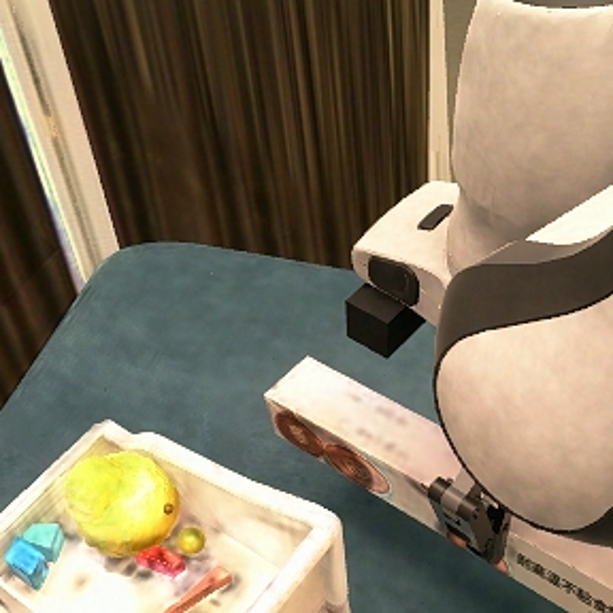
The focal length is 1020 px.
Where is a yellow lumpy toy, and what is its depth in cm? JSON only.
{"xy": [101, 501], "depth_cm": 46.7}
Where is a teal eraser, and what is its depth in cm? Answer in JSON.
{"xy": [47, 543], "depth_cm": 48.6}
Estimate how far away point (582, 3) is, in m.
0.326
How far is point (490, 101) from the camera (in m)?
0.363
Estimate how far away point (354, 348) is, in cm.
83.6
